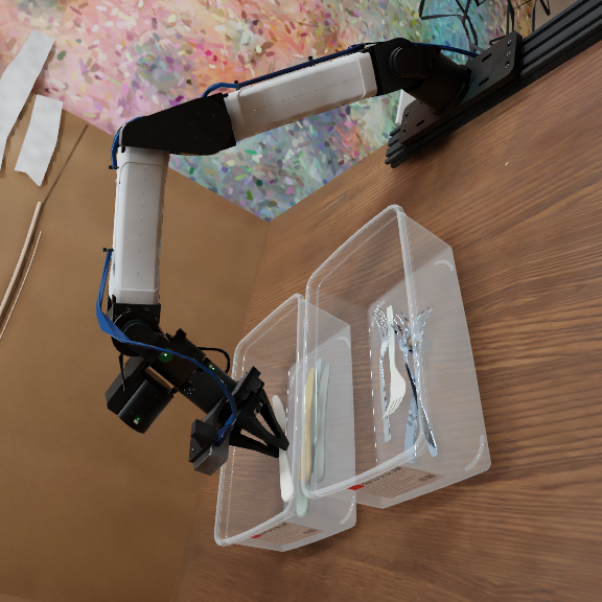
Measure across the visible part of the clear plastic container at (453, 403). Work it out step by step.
Actual size ≈ 32.4 cm
Edges: (355, 232), (400, 502)
Size in pixels = √((400 − 355)² + (502 − 232)²) = 274 px
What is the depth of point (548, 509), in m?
0.494
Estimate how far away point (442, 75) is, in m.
0.758
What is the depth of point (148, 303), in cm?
70.6
